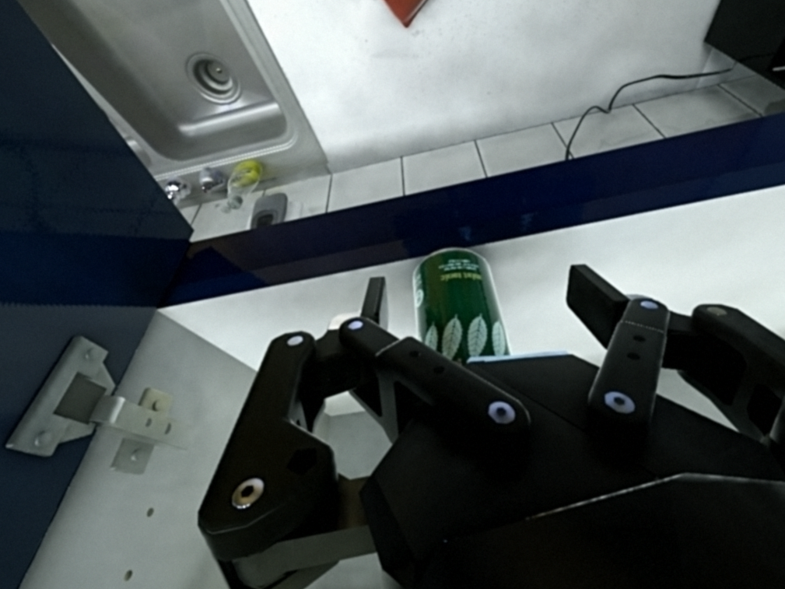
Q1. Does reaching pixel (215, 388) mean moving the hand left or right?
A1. left

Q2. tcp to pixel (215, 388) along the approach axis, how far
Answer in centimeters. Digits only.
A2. 10.1

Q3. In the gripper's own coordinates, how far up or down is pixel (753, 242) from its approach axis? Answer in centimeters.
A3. down 1.4

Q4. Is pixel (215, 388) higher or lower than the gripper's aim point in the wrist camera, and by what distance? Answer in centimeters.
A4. down 15.5

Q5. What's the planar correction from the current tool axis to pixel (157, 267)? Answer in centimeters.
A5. left 22.5, down 3.0

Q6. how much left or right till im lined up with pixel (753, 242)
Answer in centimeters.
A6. right 23.7

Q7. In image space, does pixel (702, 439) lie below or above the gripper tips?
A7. below

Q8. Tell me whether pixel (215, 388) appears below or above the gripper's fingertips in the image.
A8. below

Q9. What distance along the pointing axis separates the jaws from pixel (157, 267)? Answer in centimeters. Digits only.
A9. 9.5

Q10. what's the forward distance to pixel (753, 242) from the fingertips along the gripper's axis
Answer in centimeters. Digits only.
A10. 8.2

